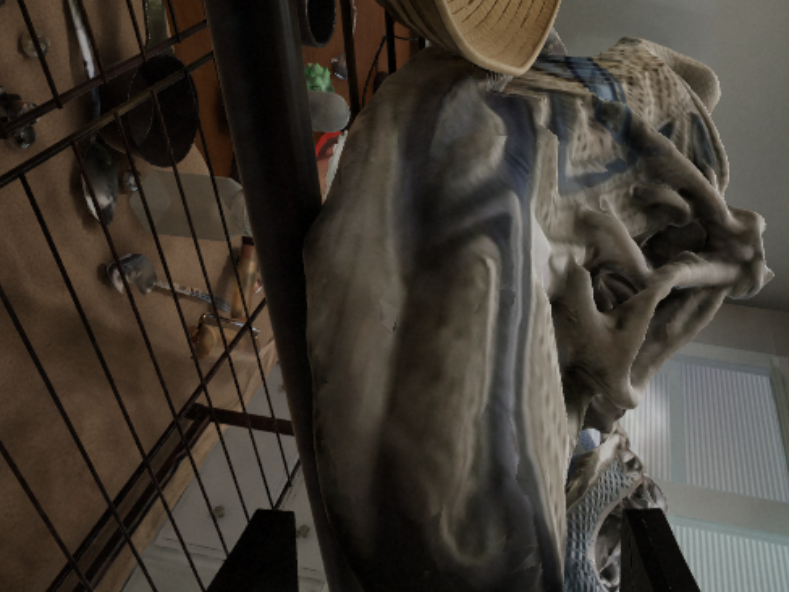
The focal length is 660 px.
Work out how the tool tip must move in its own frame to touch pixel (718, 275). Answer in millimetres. 73 millimeters right, then 36 millimeters up, then 68 millimeters forward.
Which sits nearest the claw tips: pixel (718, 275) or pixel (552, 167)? Pixel (552, 167).
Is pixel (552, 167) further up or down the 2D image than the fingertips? Up.
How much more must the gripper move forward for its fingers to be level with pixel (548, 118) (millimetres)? Around 64 millimeters.
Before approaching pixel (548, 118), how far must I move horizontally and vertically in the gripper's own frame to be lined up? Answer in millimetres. 22 millimeters right, then 81 millimeters up.
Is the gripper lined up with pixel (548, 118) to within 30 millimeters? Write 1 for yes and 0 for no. 0
